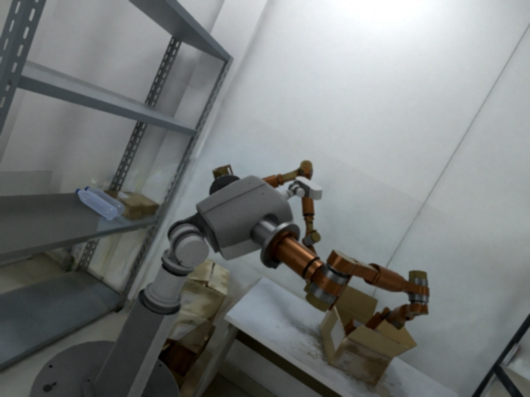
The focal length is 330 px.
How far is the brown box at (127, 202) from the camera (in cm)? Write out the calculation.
Real span ≈ 28.0 cm
Edges: (106, 190), (147, 214)
Span in the image = sqrt((147 - 106)^2 + (214 - 190)^2) = 48 px
Distance = focal length * real span / span in the image = 330 * 28.0 / 48 = 192.5 cm
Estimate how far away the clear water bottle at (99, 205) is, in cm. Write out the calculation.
Real span ≈ 25.4 cm
Edges: (78, 191), (115, 215)
Span in the image = sqrt((115 - 78)^2 + (215 - 191)^2) = 44 px
Distance = focal length * real span / span in the image = 330 * 25.4 / 44 = 190.5 cm
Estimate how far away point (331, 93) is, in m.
1.879
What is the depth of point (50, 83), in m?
1.053
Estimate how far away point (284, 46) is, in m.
1.936
